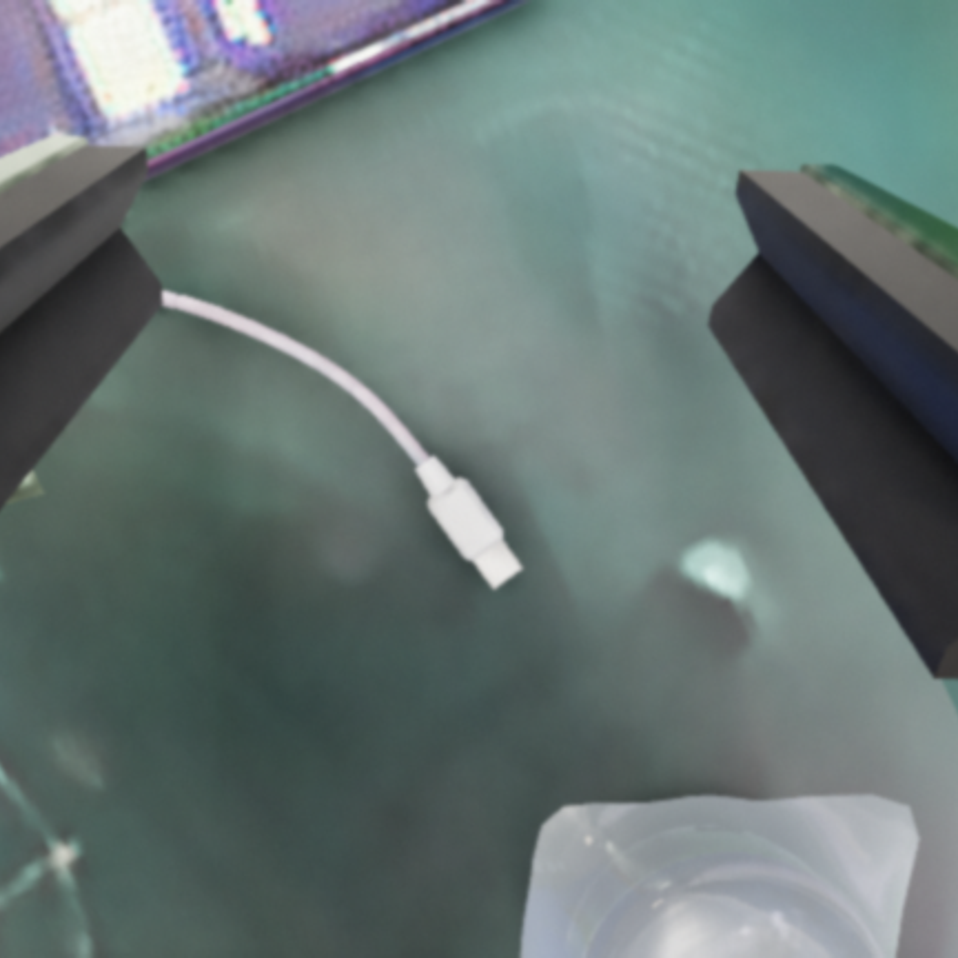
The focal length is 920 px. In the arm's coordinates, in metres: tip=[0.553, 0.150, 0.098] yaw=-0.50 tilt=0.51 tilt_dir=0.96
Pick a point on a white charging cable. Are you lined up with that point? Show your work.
White charging cable: at (313, 355)
Going straight down, the gripper lands at: (418, 289)
Gap right in the image ≈ -0.021 m
Gap up in the image ≈ -0.015 m
Image right, in the arm's axes = (cos(yaw), sin(yaw)) = (cos(-0.50), sin(-0.50)) = (0.878, -0.479)
Image up, in the arm's axes = (-sin(yaw), cos(yaw)) = (0.479, 0.878)
Move = gap right * image right + gap up * image up = -0.021 * (0.878, -0.479) + (-0.015) * (0.479, 0.878) = (-0.026, -0.003) m
New position = tip + move = (0.553, 0.150) + (-0.026, -0.003) = (0.527, 0.147) m
Distance to move = sqrt((-0.026)^2 + (-0.003)^2) = 0.026 m
Lined up (within 0.02 m)? 0.026 >= 0.02, so no
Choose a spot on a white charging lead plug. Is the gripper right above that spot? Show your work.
White charging lead plug: at (462, 524)
Going straight down, the gripper lands at: (418, 289)
Gap right in the image ≈ 0.010 m
Gap up in the image ≈ -0.046 m
Image right, in the arm's axes = (cos(yaw), sin(yaw)) = (cos(-0.50), sin(-0.50)) = (0.878, -0.479)
Image up, in the arm's axes = (-sin(yaw), cos(yaw)) = (0.479, 0.878)
Move = gap right * image right + gap up * image up = 0.010 * (0.878, -0.479) + (-0.046) * (0.479, 0.878) = (-0.013, -0.045) m
New position = tip + move = (0.553, 0.150) + (-0.013, -0.045) = (0.540, 0.105) m
Distance to move = sqrt((-0.013)^2 + (-0.045)^2) = 0.047 m
Lined up (within 0.02 m)? 0.047 >= 0.02, so no
